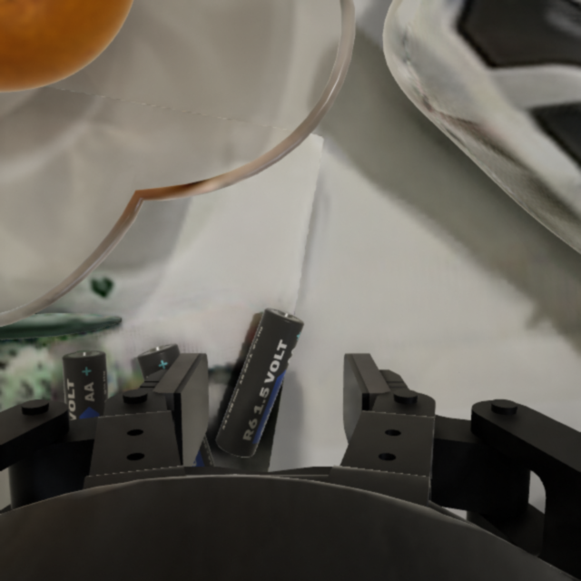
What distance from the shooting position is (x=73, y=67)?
0.527 feet

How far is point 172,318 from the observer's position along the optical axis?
0.675ft

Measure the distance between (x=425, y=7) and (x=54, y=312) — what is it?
15.1 centimetres

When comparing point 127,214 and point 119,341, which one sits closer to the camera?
point 127,214

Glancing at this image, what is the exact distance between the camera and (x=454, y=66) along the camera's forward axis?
0.148 meters

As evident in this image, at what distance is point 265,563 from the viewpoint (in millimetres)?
27

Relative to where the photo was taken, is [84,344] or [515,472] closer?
[515,472]

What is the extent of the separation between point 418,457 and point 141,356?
129mm

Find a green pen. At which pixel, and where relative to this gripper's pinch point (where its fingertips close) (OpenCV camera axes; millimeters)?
[82,323], offset (-65, -17, 36)

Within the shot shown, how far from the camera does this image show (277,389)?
196mm

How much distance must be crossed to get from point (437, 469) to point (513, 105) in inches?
3.60

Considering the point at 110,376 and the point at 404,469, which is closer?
the point at 404,469

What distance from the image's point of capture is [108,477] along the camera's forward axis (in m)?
0.073

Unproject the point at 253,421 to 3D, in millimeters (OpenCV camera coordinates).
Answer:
(-12, 43, 194)

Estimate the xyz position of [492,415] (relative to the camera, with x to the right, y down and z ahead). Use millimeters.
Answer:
(39, 24, 114)

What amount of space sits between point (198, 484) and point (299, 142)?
0.102 m

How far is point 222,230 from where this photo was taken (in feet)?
0.663

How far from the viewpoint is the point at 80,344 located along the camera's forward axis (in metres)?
0.208
